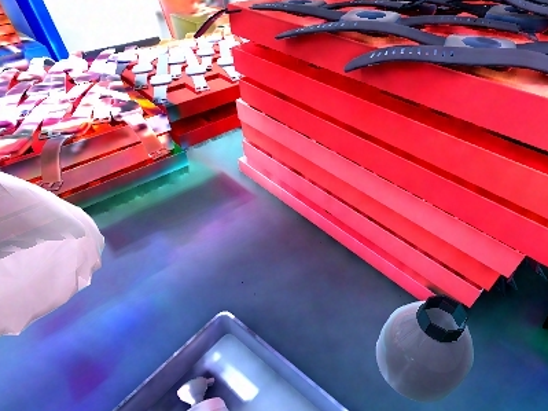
1. To grasp the bottle at 420,347, what opening width is needed?
2.8 inches.
2. closest to cam between the red tray at 433,271 and the bottle at 420,347?
The bottle.
